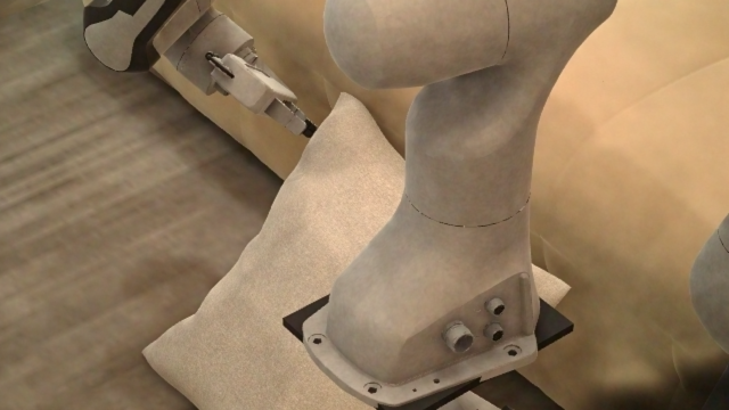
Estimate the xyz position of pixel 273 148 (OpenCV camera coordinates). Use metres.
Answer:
(-0.118, -0.074, 2.429)

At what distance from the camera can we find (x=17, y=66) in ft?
9.11

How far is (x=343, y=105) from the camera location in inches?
86.48

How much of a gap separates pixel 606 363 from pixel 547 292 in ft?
0.39

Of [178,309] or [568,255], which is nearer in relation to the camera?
[568,255]

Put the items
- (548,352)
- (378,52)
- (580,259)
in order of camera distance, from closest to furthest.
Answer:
(378,52) → (580,259) → (548,352)

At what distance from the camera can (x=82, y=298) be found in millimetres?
2369

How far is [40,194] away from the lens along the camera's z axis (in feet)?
8.32

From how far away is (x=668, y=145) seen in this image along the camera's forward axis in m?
1.94

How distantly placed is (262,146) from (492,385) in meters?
0.47

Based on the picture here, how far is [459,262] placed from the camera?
1599mm

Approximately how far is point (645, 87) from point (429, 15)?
63.6 centimetres

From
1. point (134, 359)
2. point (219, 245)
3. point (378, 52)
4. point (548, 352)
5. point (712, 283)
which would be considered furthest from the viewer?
point (219, 245)

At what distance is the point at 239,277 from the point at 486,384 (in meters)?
0.34

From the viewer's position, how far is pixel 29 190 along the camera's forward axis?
8.343 feet

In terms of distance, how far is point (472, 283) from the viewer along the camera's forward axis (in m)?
1.60

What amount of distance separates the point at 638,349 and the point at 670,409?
0.238 feet

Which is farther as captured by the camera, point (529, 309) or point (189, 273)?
point (189, 273)

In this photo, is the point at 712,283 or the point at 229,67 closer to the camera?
the point at 712,283

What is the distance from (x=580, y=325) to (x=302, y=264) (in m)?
0.31

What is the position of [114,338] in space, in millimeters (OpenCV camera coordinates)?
(-310, 166, 2310)

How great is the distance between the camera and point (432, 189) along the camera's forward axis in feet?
5.16

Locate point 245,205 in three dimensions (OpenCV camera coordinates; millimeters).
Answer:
(-161, 1, 2515)
